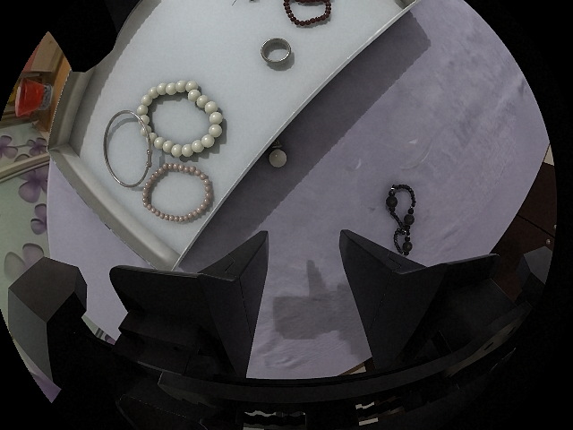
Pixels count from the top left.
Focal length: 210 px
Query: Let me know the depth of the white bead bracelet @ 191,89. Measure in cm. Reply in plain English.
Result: The camera is separated from the white bead bracelet @ 191,89 by 12.6 centimeters.
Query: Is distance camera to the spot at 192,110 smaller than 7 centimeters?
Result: No.
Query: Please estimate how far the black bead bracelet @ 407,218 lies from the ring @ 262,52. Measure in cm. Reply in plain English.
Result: The estimated distance from the ring @ 262,52 to the black bead bracelet @ 407,218 is 18.3 centimeters.
